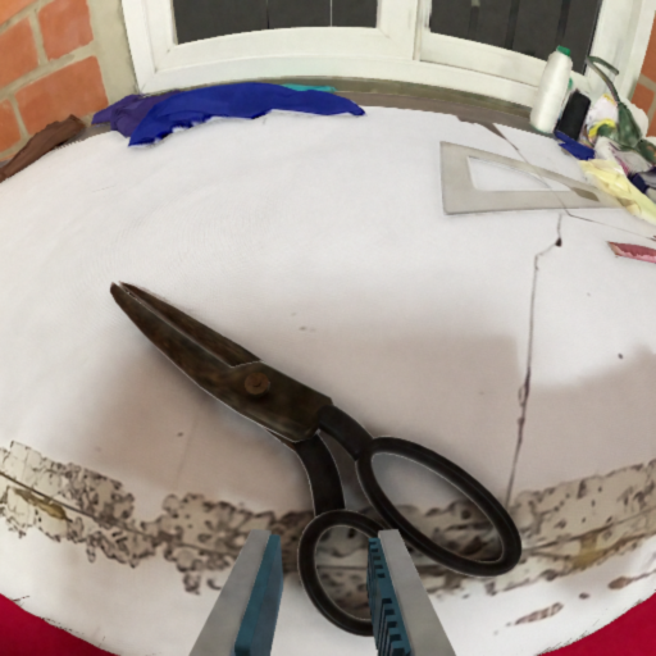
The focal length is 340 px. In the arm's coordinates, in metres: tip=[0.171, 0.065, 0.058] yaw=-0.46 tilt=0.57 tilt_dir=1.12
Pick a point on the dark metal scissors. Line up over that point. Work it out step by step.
Dark metal scissors: pixel (254, 377)
Where the gripper would land: (326, 557)
Error right in the image ≈ -0.031 m
Error up in the image ≈ 0.075 m
Image right, in the arm's axes = (cos(yaw), sin(yaw)) = (cos(-0.46), sin(-0.46)) = (0.896, -0.444)
Image up, in the arm's axes = (-sin(yaw), cos(yaw)) = (0.444, 0.896)
Move = error right * image right + error up * image up = -0.031 * (0.896, -0.444) + 0.075 * (0.444, 0.896) = (0.006, 0.081) m
New position = tip + move = (0.171, 0.065) + (0.006, 0.081) = (0.177, 0.146) m
Distance to move = sqrt(0.006^2 + 0.081^2) = 0.081 m
Lined up before moving (within 0.02 m)? 0.081 >= 0.02, so no
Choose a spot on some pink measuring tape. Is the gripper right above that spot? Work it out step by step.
Pink measuring tape: pixel (632, 253)
Where the gripper would land: (326, 557)
Error right in the image ≈ 0.305 m
Error up in the image ≈ 0.206 m
Image right, in the arm's axes = (cos(yaw), sin(yaw)) = (cos(-0.46), sin(-0.46)) = (0.896, -0.444)
Image up, in the arm's axes = (-sin(yaw), cos(yaw)) = (0.444, 0.896)
Move = error right * image right + error up * image up = 0.305 * (0.896, -0.444) + 0.206 * (0.444, 0.896) = (0.365, 0.049) m
New position = tip + move = (0.171, 0.065) + (0.365, 0.049) = (0.536, 0.114) m
Distance to move = sqrt(0.365^2 + 0.049^2) = 0.368 m
Lined up (within 0.02 m)? 0.368 >= 0.02, so no
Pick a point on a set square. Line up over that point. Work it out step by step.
Set square: pixel (463, 195)
Where the gripper would land: (326, 557)
Error right in the image ≈ 0.119 m
Error up in the image ≈ 0.258 m
Image right, in the arm's axes = (cos(yaw), sin(yaw)) = (cos(-0.46), sin(-0.46)) = (0.896, -0.444)
Image up, in the arm's axes = (-sin(yaw), cos(yaw)) = (0.444, 0.896)
Move = error right * image right + error up * image up = 0.119 * (0.896, -0.444) + 0.258 * (0.444, 0.896) = (0.221, 0.178) m
New position = tip + move = (0.171, 0.065) + (0.221, 0.178) = (0.392, 0.243) m
Distance to move = sqrt(0.221^2 + 0.178^2) = 0.284 m
Lined up before moving (within 0.02 m)? 0.284 >= 0.02, so no
